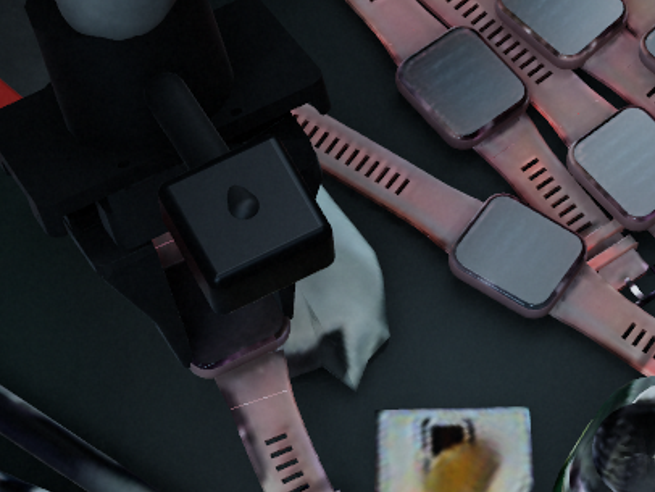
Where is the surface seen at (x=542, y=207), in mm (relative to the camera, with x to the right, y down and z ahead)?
(80, -14, 1391)

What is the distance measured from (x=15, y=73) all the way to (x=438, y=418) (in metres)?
0.781

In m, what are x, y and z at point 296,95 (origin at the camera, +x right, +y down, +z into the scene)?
(-0.010, -0.048, 1.202)

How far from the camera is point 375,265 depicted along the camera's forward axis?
1.376 m

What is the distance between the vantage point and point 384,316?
136.7cm

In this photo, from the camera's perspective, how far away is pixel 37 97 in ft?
4.062

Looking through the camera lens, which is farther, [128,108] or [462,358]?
[462,358]

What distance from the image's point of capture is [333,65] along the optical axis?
1.422m

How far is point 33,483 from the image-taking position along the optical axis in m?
1.338

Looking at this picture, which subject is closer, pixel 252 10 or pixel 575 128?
pixel 252 10

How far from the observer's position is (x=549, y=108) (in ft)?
4.621

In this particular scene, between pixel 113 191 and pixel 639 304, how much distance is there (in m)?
0.260

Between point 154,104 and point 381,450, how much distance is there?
21.7 centimetres

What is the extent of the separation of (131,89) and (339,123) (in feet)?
0.763

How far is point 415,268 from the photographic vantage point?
1.382m

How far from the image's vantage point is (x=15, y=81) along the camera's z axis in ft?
6.833
